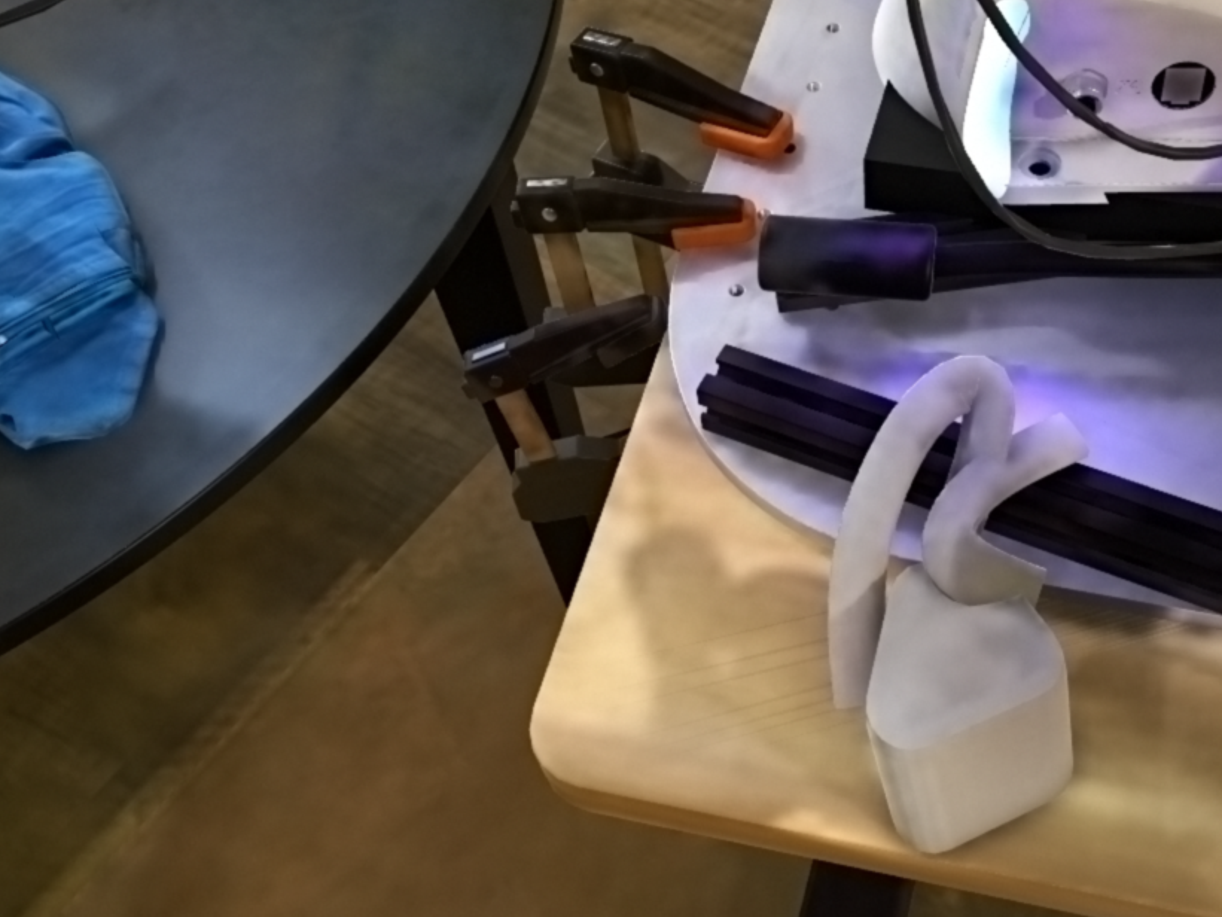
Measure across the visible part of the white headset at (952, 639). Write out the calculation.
Physical span ≈ 17.3 cm
Endpoints: (941, 851), (967, 356)
Span in pixels = sqrt((967 - 941)^2 + (851 - 356)^2) = 496 px
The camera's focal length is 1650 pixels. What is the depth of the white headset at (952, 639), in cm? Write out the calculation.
Distance = focal length * physical span / span in pixels = 1650 * 17.3 / 496 = 57.6 cm
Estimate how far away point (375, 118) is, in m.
0.890
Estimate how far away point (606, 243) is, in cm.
186.2
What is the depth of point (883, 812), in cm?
58.0
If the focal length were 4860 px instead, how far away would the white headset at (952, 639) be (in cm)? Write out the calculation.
Distance = focal length * physical span / span in pixels = 4860 * 17.3 / 496 = 169.5 cm
